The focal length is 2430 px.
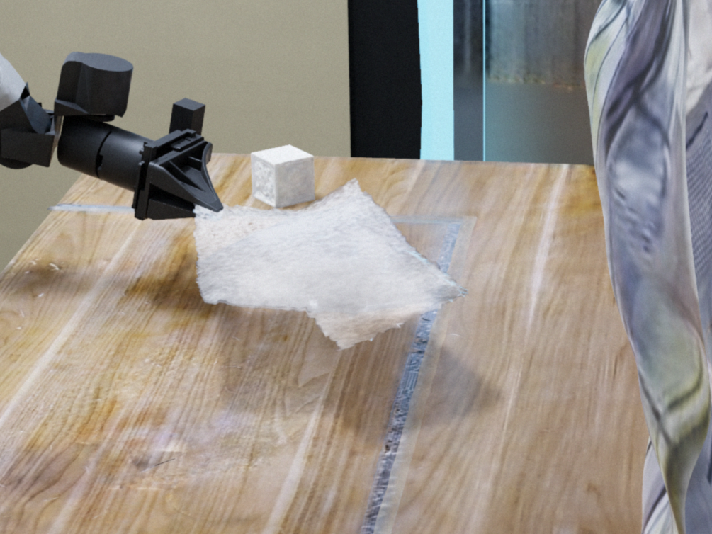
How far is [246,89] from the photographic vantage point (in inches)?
160.92

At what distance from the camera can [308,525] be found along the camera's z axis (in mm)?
1992

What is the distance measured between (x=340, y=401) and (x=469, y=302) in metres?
0.277

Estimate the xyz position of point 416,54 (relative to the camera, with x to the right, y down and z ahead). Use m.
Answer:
(0.100, -0.355, 4.057)

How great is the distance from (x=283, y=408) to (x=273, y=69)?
75.21 inches

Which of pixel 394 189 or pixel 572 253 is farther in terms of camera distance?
pixel 394 189

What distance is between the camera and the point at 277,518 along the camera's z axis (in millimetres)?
2004

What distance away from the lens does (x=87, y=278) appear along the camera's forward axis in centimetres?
254.1

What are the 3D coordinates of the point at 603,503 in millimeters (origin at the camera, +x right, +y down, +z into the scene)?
(206, 196, 2020)

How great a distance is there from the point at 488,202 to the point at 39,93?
1570 mm

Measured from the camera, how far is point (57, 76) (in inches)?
162.42

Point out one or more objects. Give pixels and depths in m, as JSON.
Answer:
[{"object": "whitish sheet", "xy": [295, 260], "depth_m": 2.273}, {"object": "small white cube", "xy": [289, 172], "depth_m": 2.738}]

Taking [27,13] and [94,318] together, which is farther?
[27,13]

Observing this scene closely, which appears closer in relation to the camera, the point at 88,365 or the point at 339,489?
the point at 339,489

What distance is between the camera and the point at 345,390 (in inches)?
88.63

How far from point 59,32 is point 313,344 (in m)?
1.859

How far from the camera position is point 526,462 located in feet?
6.883

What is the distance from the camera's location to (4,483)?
2077 millimetres
